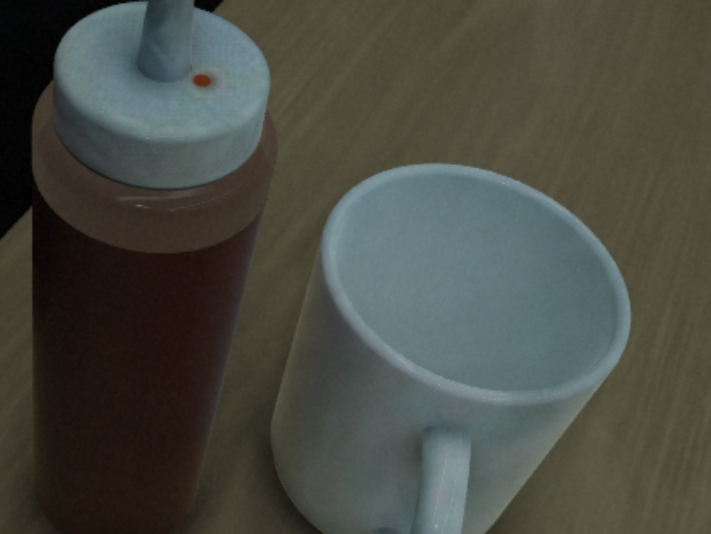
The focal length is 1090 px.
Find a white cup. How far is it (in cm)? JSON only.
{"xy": [439, 313], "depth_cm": 33.1}
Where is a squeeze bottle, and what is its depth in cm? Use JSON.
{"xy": [160, 292], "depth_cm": 21.5}
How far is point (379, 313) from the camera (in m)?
0.333
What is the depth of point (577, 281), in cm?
28.7
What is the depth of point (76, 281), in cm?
21.8
